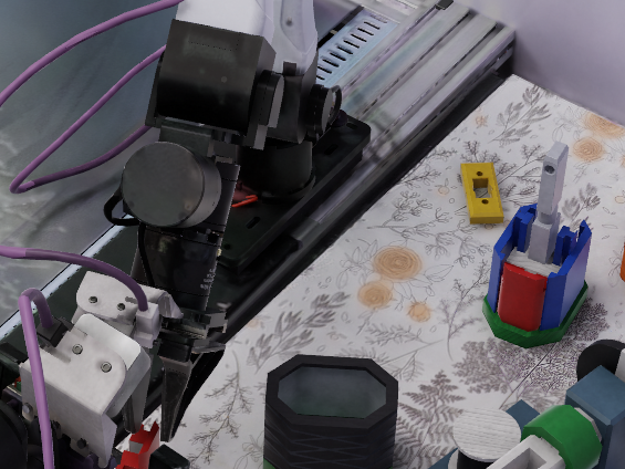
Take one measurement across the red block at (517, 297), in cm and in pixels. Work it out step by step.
Real span ≈ 3.7 cm
Edge pixels: (498, 294), (544, 301)
Span in the image = sqrt((544 - 498)^2 + (301 - 294)^2) = 47 px
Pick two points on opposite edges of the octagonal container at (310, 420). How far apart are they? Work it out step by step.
Real span ≈ 9.5 cm
Edge pixels: (264, 419), (395, 423)
Span in the image = sqrt((395 - 264)^2 + (423 - 419)^2) = 131 px
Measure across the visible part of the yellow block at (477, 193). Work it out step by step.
Real span ≈ 2.9 cm
Edge pixels: (464, 196), (498, 189)
Span in the image = sqrt((498 - 464)^2 + (196 - 189)^2) = 35 px
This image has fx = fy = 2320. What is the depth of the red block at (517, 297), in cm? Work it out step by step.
Depth = focal length * real span / span in the image = 2320 * 3.7 / 47 = 182.6 cm
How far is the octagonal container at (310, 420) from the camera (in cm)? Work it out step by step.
Depth = focal length * real span / span in the image = 2320 * 9.5 / 131 = 168.2 cm
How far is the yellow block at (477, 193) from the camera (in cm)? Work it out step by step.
Depth = focal length * real span / span in the image = 2320 * 2.9 / 35 = 192.2 cm
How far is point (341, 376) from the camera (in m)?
1.72
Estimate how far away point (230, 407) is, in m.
1.77
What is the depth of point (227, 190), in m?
1.61
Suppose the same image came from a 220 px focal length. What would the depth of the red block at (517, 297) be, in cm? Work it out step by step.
Depth = focal length * real span / span in the image = 220 * 3.7 / 47 = 17.3 cm
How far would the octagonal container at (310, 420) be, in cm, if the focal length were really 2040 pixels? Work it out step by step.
Depth = focal length * real span / span in the image = 2040 * 9.5 / 131 = 147.9 cm
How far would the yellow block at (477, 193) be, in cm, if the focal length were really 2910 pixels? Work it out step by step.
Depth = focal length * real span / span in the image = 2910 * 2.9 / 35 = 241.1 cm
